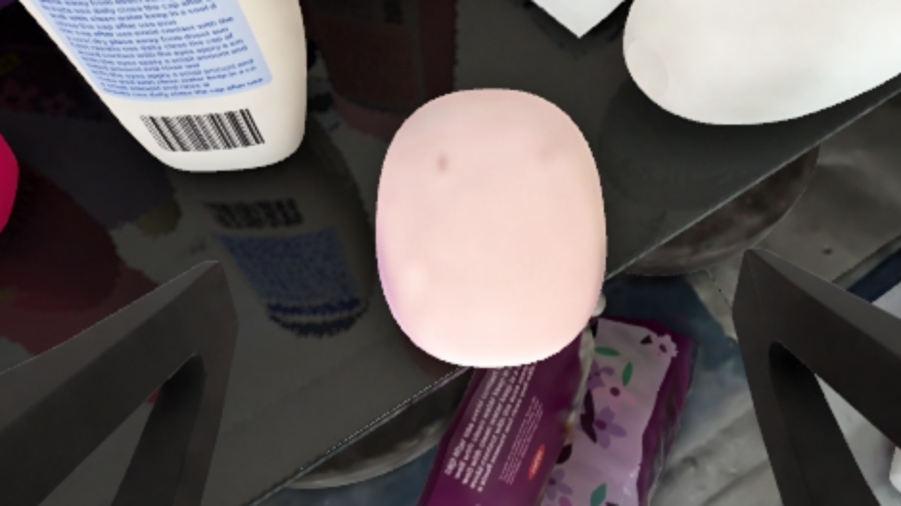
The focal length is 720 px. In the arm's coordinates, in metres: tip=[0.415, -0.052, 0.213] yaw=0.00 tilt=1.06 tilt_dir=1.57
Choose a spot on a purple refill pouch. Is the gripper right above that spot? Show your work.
Purple refill pouch: at (520, 443)
Spot straight below the gripper: (485, 481)
Gap right in the picture ~ 0.020 m
Gap up in the picture ~ 0.021 m
Picture right, in the arm's axes = (cos(yaw), sin(yaw)) = (cos(0.00), sin(0.00)) = (1.000, 0.000)
Picture up, in the arm's axes = (-sin(yaw), cos(yaw)) = (0.000, 1.000)
Move = gap right * picture right + gap up * picture up = 0.020 * (1.000, 0.000) + 0.021 * (0.000, 1.000) = (0.020, 0.021) m
Goal = tip + move = (0.415, -0.052) + (0.020, 0.021) = (0.435, -0.031) m
Distance to move = sqrt(0.020**2 + 0.021**2) = 0.029 m
Lined up (within 0.02 m)? 0.029 >= 0.02, so no
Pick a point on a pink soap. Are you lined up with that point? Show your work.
Pink soap: at (491, 200)
Spot straight below the gripper: (485, 481)
Gap right in the picture ~ 0.003 m
Gap up in the picture ~ 0.047 m
Picture right, in the arm's axes = (cos(yaw), sin(yaw)) = (cos(0.00), sin(0.00)) = (1.000, 0.000)
Picture up, in the arm's axes = (-sin(yaw), cos(yaw)) = (0.000, 1.000)
Move = gap right * picture right + gap up * picture up = 0.003 * (1.000, 0.000) + 0.047 * (0.000, 1.000) = (0.003, 0.047) m
Goal = tip + move = (0.415, -0.052) + (0.003, 0.047) = (0.418, -0.005) m
Distance to move = sqrt(0.003**2 + 0.047**2) = 0.047 m
Lined up (within 0.02 m)? 0.047 >= 0.02, so no
